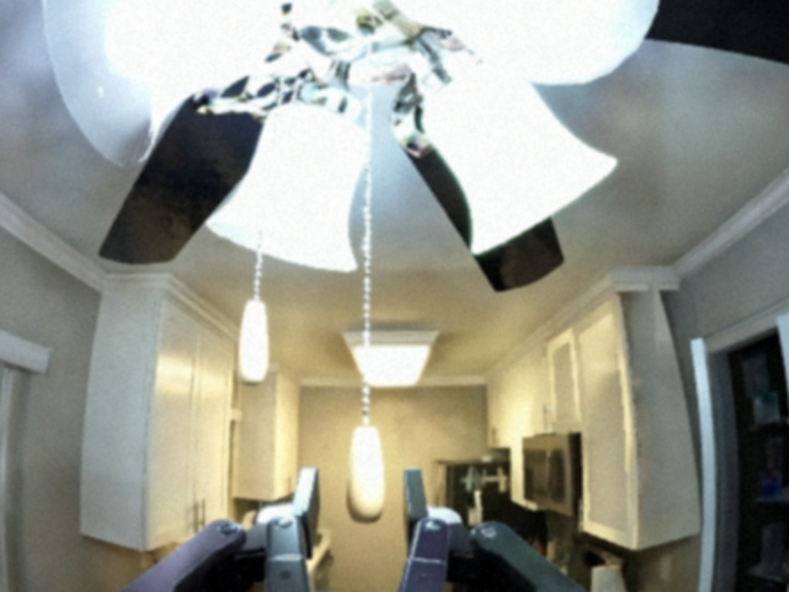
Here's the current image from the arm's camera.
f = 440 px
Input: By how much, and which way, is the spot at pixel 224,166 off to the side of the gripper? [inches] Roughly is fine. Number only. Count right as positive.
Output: -7
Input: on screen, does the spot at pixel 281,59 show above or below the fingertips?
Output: Above.
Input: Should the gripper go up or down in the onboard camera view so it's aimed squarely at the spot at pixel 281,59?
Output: up
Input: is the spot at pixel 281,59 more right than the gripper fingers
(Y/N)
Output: N.
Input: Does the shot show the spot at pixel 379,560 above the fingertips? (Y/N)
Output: N.
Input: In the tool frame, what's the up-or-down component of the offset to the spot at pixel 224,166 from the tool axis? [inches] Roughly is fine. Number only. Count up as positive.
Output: 7
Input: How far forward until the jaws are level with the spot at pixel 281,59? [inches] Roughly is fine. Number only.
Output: 8
